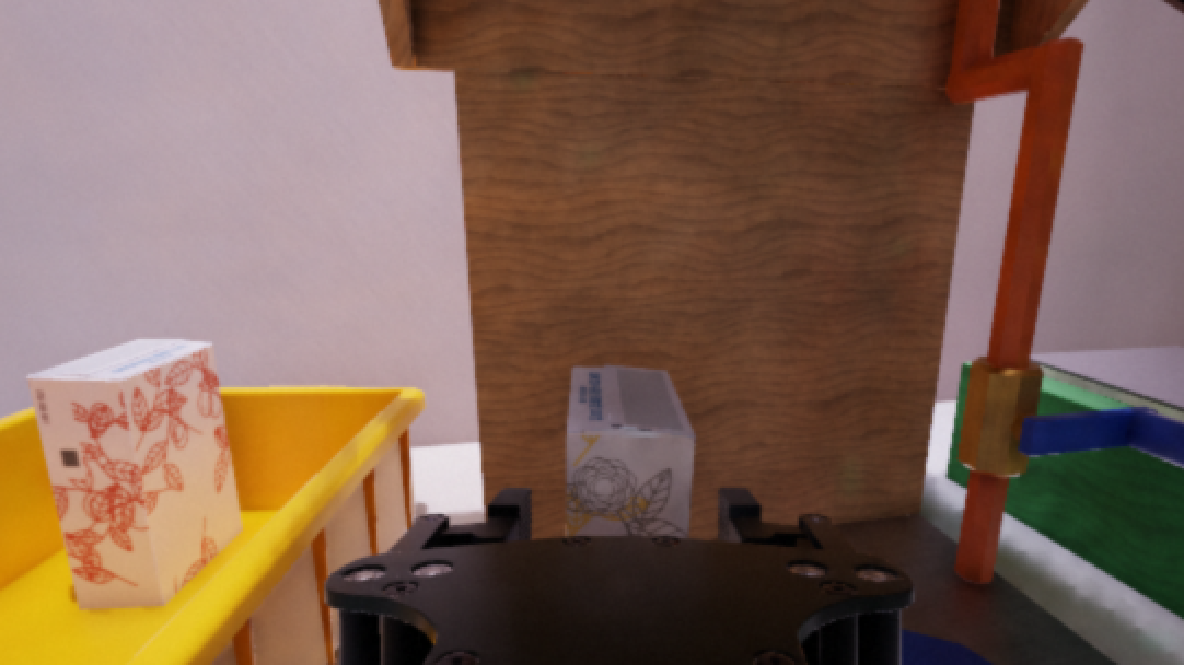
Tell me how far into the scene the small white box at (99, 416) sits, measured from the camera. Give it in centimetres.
23.1 centimeters
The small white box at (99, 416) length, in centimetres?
11.1 centimeters
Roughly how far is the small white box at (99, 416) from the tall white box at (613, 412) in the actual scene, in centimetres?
20.9 centimeters
